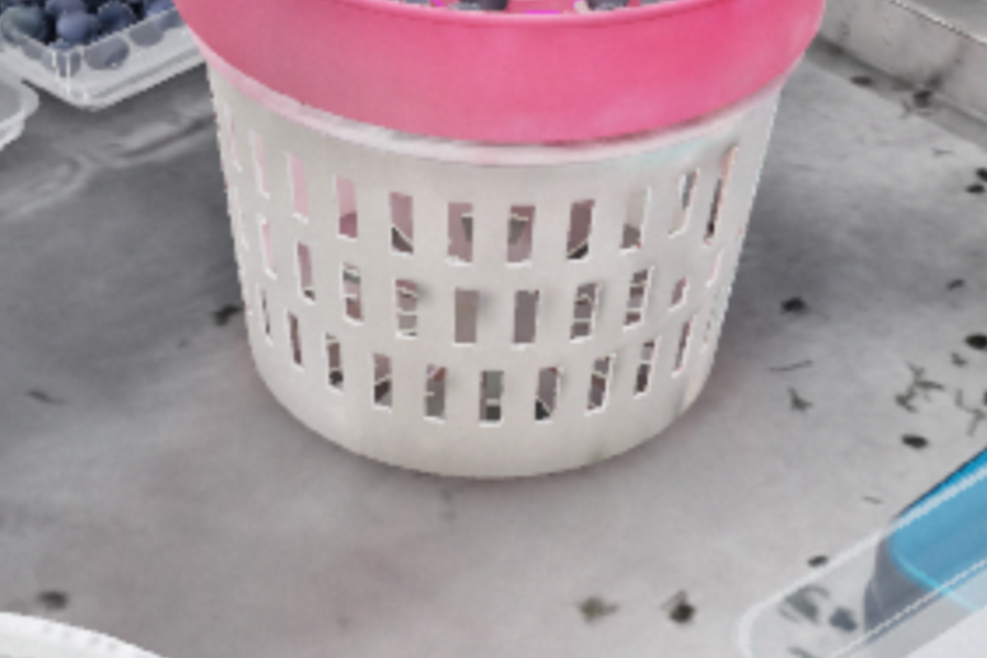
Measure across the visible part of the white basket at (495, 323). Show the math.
Actual size: about 14.3 cm
Edge pixels: (234, 248), (734, 268)
Apparent size = sqrt((734 - 234)^2 + (268 - 248)^2) = 500 px
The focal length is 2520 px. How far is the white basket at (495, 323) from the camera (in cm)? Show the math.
Distance = focal length * actual size / apparent size = 2520 * 14.3 / 500 = 72.1 cm
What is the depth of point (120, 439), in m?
0.726
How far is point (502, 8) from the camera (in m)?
0.686
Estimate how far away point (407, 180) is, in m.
0.659
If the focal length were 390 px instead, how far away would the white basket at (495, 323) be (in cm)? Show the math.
Distance = focal length * actual size / apparent size = 390 * 14.3 / 500 = 11.2 cm
